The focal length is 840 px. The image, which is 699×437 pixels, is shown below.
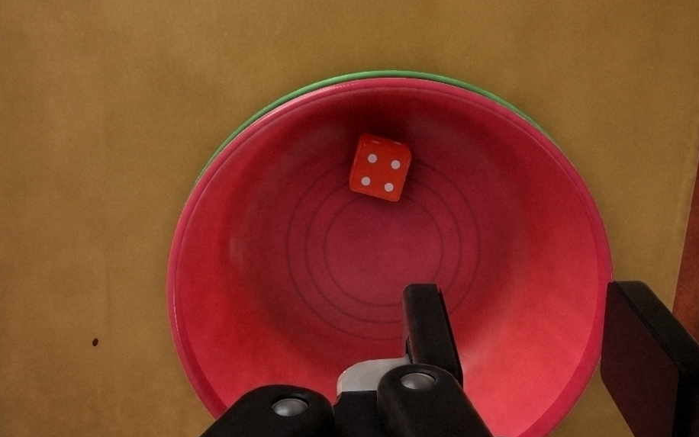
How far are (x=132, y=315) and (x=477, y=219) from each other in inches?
4.67

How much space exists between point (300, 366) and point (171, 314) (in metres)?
0.063

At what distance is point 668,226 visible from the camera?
272 mm

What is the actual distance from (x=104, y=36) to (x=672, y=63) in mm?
173

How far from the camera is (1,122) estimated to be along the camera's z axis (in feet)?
0.856

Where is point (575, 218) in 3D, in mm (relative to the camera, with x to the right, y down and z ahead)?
(63, 0, 234)

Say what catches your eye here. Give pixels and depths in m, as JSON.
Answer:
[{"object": "red dice", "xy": [373, 155], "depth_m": 0.242}]

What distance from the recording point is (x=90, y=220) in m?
0.270

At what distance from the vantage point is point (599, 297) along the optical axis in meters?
0.230

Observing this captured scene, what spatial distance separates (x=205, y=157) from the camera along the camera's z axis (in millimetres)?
265

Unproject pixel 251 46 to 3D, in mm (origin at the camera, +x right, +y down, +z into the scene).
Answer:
(-30, -52, 255)

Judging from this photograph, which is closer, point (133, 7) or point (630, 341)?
point (630, 341)

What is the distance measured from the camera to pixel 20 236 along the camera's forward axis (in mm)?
272

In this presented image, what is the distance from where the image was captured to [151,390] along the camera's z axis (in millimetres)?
288

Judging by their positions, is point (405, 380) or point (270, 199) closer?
point (405, 380)

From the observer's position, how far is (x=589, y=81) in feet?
0.848

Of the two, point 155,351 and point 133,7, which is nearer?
point 133,7

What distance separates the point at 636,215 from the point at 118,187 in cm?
16.6
